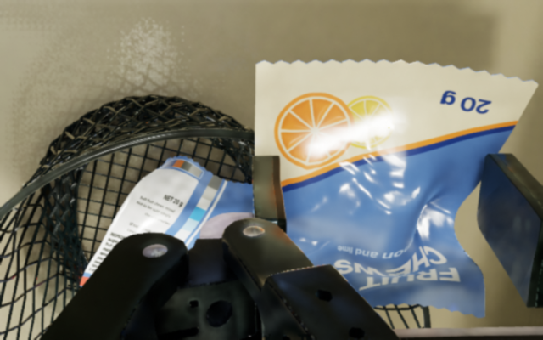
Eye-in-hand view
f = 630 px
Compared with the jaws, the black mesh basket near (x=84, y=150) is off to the left.
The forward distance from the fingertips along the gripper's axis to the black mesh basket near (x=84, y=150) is 0.045 meters.
